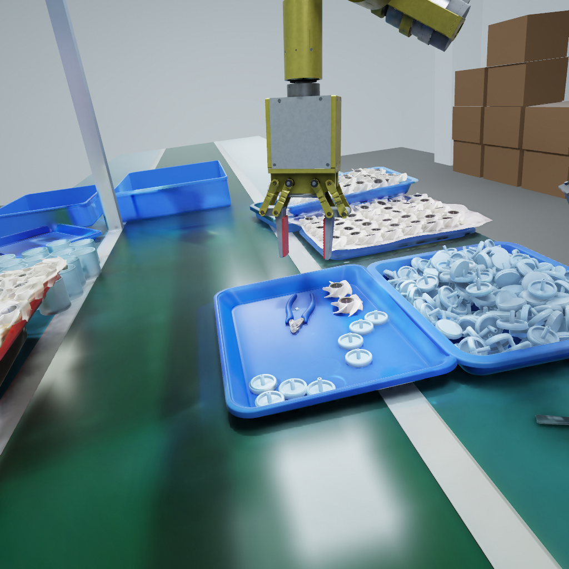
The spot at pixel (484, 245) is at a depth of 0.719m.
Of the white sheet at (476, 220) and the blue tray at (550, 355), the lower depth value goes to the blue tray.
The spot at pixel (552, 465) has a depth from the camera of 0.384m.
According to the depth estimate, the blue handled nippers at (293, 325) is 0.640m from the camera.
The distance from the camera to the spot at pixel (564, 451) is 0.396m.
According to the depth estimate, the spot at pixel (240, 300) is 0.750m from the camera.
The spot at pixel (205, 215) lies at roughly 1.382m from the camera.
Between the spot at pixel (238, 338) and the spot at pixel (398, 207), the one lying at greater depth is the spot at pixel (398, 207).
